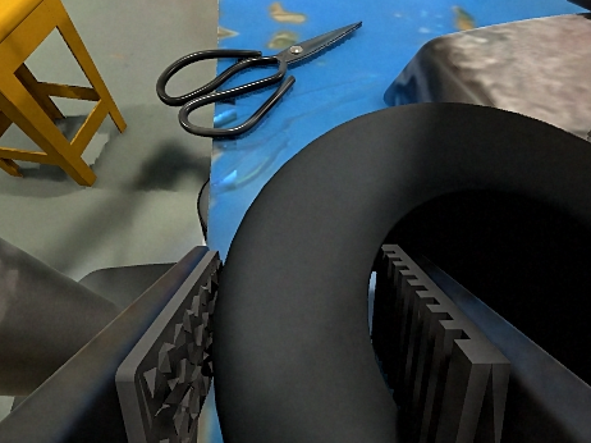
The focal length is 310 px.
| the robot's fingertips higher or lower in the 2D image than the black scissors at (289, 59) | lower |
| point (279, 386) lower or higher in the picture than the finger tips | lower |
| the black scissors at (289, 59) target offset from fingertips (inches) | 0 left / 4 up / 9 forward |
